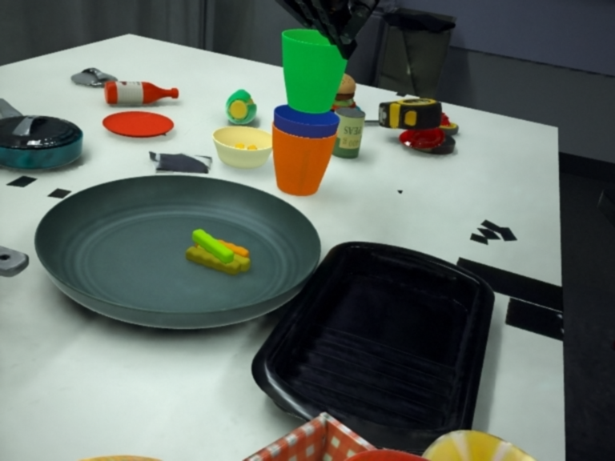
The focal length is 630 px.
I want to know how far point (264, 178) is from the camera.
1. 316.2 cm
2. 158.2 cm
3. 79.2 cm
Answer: 3
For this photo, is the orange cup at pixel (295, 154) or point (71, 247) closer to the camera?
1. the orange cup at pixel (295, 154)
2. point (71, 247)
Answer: 2
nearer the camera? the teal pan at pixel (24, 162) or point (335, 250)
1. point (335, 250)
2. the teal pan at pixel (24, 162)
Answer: 1
